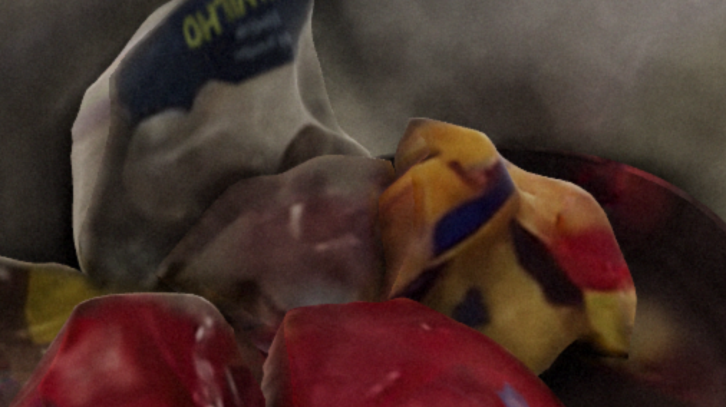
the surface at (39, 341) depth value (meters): 0.484
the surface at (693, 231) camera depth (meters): 0.494
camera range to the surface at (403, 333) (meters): 0.405
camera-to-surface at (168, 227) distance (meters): 0.513
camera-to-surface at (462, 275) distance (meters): 0.460
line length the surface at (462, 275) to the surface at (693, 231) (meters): 0.117
